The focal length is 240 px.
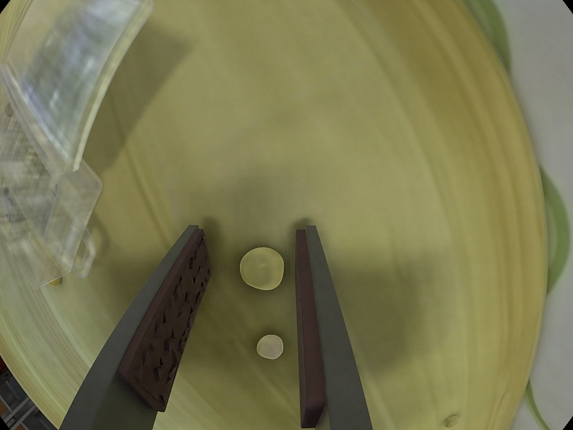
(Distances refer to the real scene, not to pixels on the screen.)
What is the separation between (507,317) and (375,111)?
0.155m

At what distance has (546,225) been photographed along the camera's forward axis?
0.093m

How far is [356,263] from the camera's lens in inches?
3.68

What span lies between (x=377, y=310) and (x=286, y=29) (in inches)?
5.04

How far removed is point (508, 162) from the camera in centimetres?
8.8

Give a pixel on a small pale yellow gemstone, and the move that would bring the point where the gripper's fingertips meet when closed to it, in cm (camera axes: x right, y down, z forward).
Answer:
(268,274), offset (0.5, 0.9, 0.5)

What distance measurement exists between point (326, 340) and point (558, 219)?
173mm

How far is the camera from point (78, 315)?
0.322 ft

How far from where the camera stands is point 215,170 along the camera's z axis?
0.089 metres

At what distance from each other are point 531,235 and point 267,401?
185mm

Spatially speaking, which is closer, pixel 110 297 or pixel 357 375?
pixel 357 375

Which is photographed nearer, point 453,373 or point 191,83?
point 191,83

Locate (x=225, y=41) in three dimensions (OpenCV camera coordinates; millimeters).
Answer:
(-26, -73, 81)

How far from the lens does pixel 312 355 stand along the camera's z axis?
0.036m

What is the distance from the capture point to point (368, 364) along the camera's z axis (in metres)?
0.101

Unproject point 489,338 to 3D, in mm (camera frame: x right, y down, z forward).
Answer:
(132, 80, 102)

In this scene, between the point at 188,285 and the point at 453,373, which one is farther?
the point at 453,373

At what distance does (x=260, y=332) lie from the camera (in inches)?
3.84
